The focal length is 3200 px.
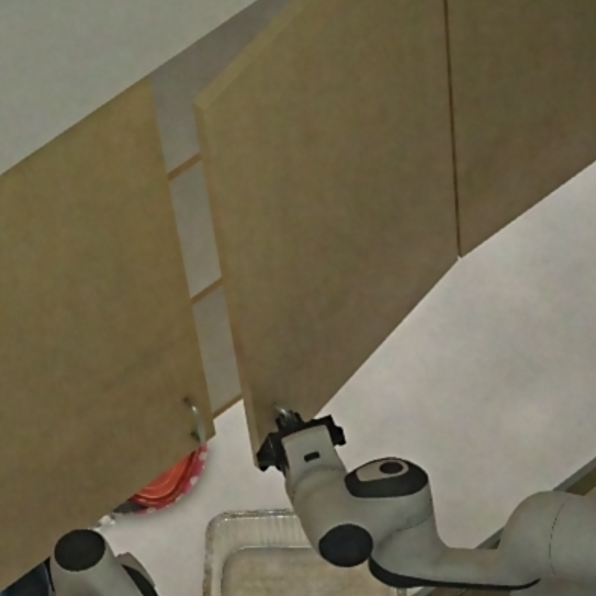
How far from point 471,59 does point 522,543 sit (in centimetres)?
67.7

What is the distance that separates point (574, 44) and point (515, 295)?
67.6 centimetres

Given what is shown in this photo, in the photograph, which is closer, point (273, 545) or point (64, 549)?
point (64, 549)

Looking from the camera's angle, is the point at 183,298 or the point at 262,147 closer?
the point at 262,147

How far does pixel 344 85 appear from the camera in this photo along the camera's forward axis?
4.083m

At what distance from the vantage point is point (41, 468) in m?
4.344

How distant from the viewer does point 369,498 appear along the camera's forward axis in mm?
4225

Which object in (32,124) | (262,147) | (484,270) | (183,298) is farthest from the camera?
(484,270)

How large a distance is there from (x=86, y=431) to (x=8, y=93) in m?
0.812

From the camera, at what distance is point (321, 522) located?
13.796ft

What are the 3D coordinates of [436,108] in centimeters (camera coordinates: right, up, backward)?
(18.8, 25.8, -436.5)

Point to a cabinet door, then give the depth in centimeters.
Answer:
(327,127), 411.2 centimeters

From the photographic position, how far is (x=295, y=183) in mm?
4126

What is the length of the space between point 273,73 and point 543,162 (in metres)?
0.900

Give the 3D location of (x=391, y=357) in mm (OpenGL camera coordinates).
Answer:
(146, -94, -5043)

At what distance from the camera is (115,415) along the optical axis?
14.368 feet

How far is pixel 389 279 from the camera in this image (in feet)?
14.976

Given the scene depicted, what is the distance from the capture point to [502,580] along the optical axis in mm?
4200
